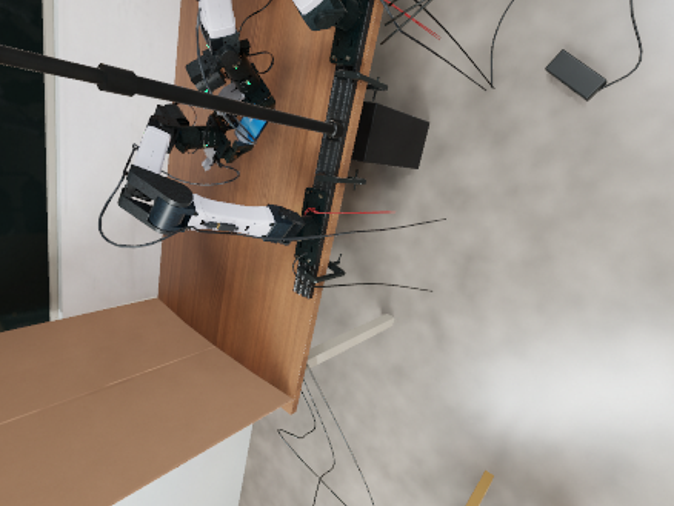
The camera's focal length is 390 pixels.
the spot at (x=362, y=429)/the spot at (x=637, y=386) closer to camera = The spot at (x=637, y=386).
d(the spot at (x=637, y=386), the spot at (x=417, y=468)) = 0.96 m.
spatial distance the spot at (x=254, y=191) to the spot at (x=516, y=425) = 1.31 m.
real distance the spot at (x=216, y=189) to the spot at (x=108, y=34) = 0.56 m.
